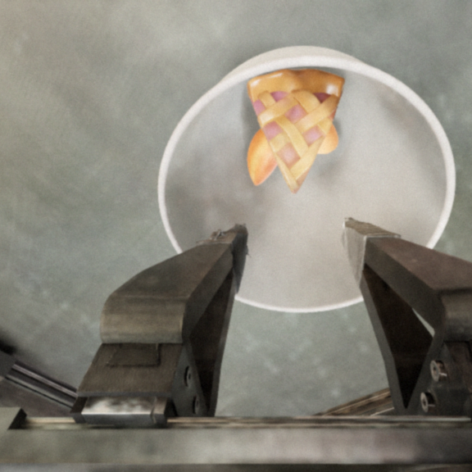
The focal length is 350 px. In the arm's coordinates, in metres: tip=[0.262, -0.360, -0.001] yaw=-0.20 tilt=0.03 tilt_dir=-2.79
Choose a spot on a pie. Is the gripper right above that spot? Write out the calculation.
Pie: pixel (300, 135)
Going straight down, the gripper lands at: (292, 170)
Gap right in the picture ≈ 0.004 m
Gap up in the picture ≈ 0.015 m
Picture right, in the arm's axes = (cos(yaw), sin(yaw)) = (cos(-0.20), sin(-0.20)) = (0.980, -0.199)
Picture up, in the arm's axes = (-sin(yaw), cos(yaw)) = (0.199, 0.980)
Move = gap right × picture right + gap up × picture up = 0.004 × (0.980, -0.199) + 0.015 × (0.199, 0.980) = (0.007, 0.014) m
Goal = tip + move = (0.262, -0.360) + (0.007, 0.014) = (0.269, -0.346) m
Length of the move = √(0.007² + 0.014²) = 0.016 m
Lined up (within 0.02 m)? 0.016 < 0.02, so yes
